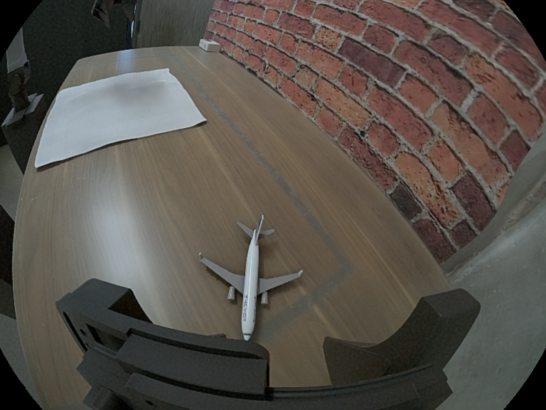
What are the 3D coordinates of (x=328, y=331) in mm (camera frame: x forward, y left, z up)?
(237, -72, -165)

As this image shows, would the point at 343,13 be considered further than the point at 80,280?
Yes

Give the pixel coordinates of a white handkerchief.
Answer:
(143, 100)

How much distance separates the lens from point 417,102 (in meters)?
0.343

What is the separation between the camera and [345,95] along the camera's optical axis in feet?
1.573

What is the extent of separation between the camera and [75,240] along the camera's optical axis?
0.195m

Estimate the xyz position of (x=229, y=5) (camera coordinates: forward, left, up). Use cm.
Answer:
(71.8, 22.0, 100.4)

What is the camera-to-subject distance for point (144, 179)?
0.293 m

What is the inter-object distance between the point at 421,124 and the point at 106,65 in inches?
41.99

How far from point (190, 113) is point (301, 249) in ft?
1.261

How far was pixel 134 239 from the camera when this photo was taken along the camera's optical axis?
0.232 metres

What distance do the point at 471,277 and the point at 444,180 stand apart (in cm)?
25.0

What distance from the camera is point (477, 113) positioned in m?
0.240

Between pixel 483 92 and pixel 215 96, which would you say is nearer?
pixel 483 92

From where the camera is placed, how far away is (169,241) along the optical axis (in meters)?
0.249

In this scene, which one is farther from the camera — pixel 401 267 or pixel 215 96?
pixel 215 96

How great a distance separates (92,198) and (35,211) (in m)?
0.117

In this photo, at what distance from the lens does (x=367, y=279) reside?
30.7 cm
